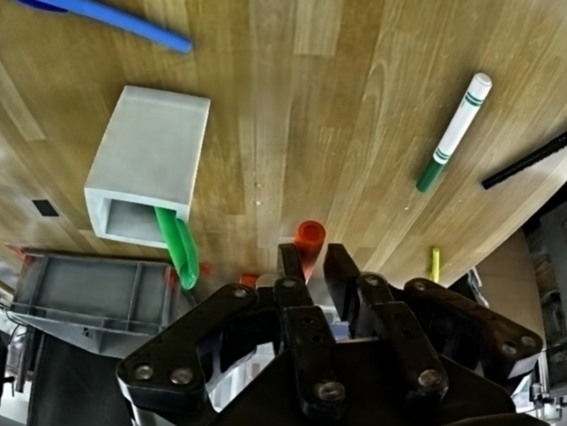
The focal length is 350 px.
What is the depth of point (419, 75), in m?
0.214
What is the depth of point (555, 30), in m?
0.152
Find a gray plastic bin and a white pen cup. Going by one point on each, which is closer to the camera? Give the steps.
Gray plastic bin: pixel (99, 301), depth ≈ 49.4 cm
White pen cup: pixel (150, 167), depth ≈ 20.7 cm
Depths: 20.7 < 49.4
Closer to the camera: white pen cup
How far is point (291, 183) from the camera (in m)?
0.337
